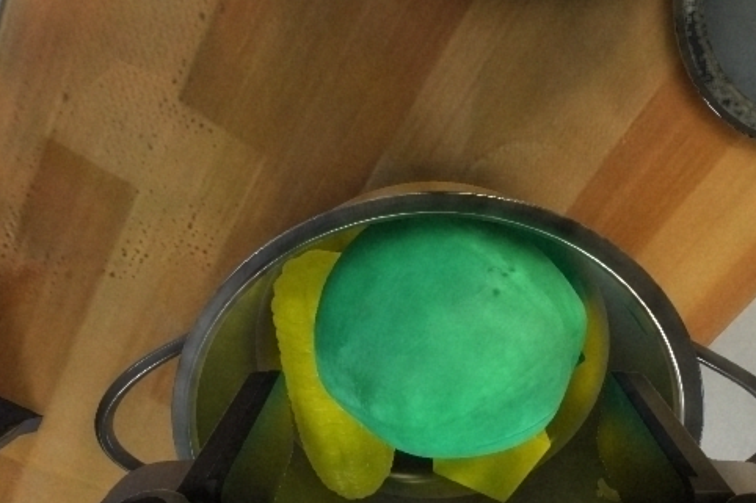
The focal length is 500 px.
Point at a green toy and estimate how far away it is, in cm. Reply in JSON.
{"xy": [408, 345], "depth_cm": 9.8}
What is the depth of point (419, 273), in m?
0.10
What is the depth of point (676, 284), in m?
0.18
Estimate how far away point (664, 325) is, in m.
0.11
